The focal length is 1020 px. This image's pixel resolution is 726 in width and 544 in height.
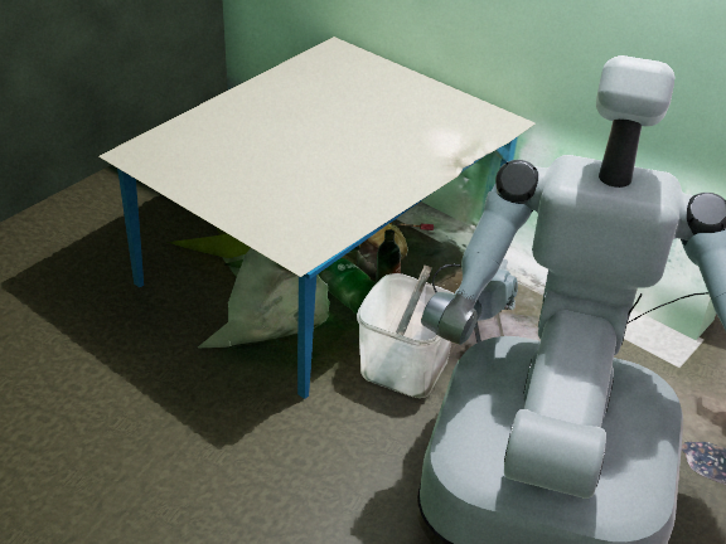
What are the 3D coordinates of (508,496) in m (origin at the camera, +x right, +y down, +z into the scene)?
(0.323, 0.499, 2.260)

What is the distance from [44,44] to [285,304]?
45.49 inches

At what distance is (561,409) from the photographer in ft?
7.251

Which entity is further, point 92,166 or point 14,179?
point 92,166

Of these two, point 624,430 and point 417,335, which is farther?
point 417,335

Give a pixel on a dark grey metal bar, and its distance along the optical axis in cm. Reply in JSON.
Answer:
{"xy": [398, 331], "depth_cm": 286.2}

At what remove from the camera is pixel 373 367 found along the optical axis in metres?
2.826

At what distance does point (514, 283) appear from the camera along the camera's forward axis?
103.07 inches

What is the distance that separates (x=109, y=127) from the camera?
357.9 centimetres

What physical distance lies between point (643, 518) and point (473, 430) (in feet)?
1.392

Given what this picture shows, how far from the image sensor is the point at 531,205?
7.648ft

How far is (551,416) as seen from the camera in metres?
2.199

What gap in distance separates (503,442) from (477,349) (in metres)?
0.326

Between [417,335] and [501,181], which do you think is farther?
[417,335]

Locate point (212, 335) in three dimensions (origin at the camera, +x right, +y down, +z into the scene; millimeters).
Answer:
(-435, 184, 2929)

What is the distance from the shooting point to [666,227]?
2196mm

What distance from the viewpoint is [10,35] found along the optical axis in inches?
121.94

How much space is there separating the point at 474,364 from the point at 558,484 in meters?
0.493
